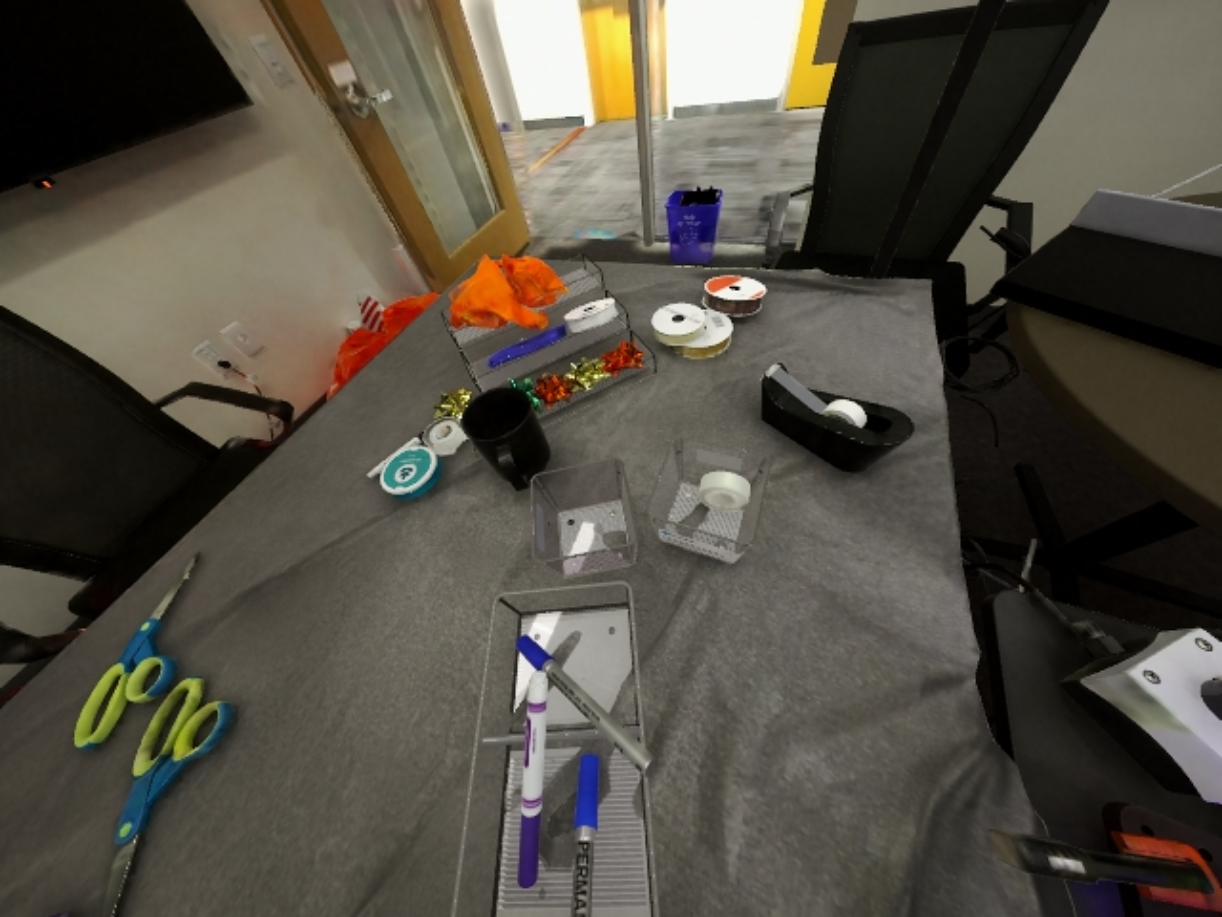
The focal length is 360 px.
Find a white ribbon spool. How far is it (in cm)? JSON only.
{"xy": [674, 333], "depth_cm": 54.8}
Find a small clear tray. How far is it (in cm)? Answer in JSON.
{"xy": [594, 528], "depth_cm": 42.2}
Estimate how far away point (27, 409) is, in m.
0.752
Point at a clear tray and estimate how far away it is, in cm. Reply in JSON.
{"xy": [680, 457], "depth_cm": 40.8}
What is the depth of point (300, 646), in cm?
39.7
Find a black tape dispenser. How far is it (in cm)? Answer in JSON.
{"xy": [865, 446], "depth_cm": 37.2}
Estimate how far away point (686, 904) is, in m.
0.252
